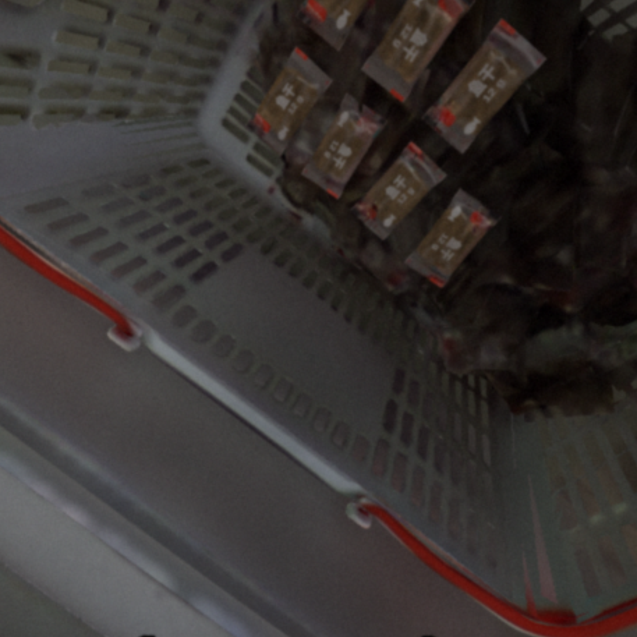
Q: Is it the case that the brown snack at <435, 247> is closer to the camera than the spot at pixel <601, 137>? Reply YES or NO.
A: NO
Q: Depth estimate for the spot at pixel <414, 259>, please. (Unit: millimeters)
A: 377 mm
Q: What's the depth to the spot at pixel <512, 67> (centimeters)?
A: 28.8 cm
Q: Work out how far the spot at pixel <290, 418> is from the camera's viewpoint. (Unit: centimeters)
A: 28.4 cm
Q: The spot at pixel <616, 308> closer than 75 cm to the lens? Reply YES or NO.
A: YES
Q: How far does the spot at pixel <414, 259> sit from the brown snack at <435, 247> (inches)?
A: 0.8 in
